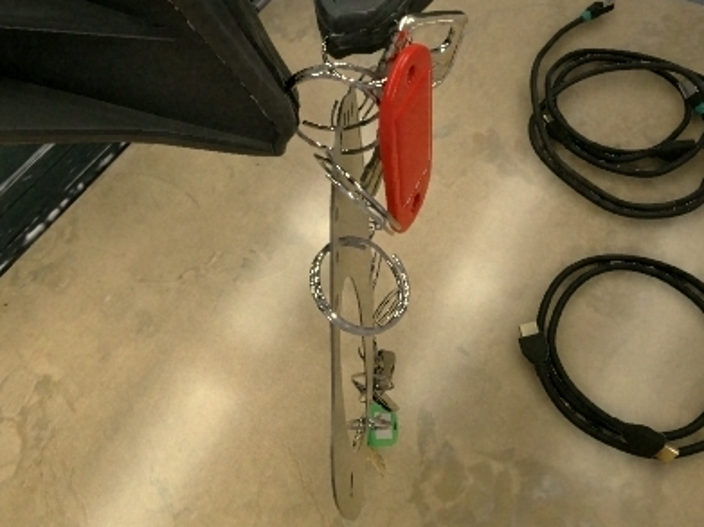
The metal key holder plate at pixel 357,243 is at a depth of 0.12 m.
Between the metal key holder plate at pixel 357,243 and the red key tag at pixel 402,159, the distance is 0.02 m.
When the red key tag at pixel 402,159 and the coiled black cable at pixel 532,333 are compared by distance to the camera, the closer is the red key tag.
The depth of the point at 442,0 is 0.59 m.
